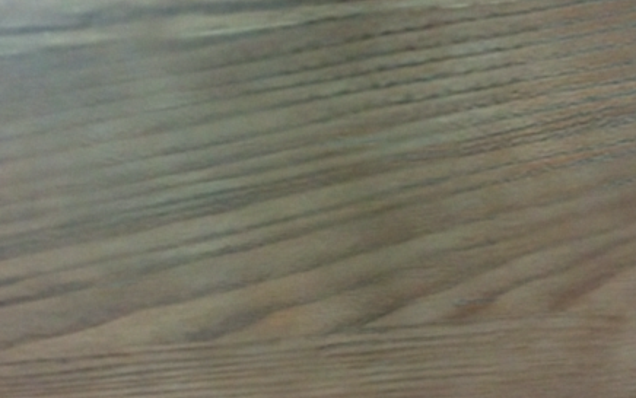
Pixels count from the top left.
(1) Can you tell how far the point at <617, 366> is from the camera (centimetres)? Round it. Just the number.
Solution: 35
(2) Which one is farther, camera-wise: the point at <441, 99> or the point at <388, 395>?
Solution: point at <388, 395>
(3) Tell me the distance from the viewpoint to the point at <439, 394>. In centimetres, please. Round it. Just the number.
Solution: 36
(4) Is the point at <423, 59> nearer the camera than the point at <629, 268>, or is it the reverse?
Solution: point at <423, 59>
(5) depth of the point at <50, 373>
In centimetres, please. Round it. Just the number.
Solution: 34
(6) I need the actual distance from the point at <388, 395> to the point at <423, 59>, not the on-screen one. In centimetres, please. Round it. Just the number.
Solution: 14
